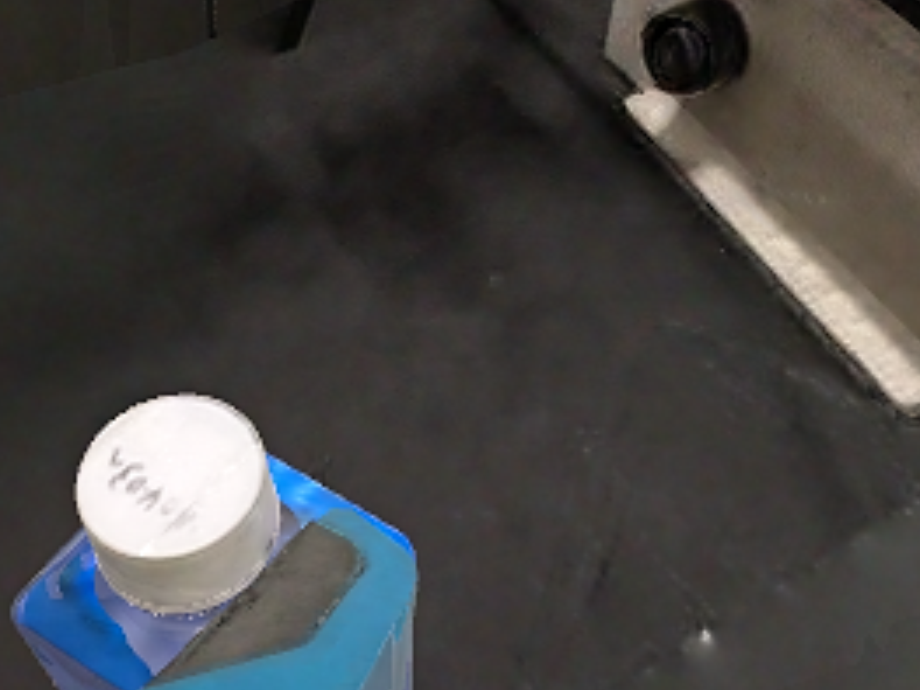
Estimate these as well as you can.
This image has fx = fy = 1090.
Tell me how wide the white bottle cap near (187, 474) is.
0.037m
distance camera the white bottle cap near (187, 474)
0.225m
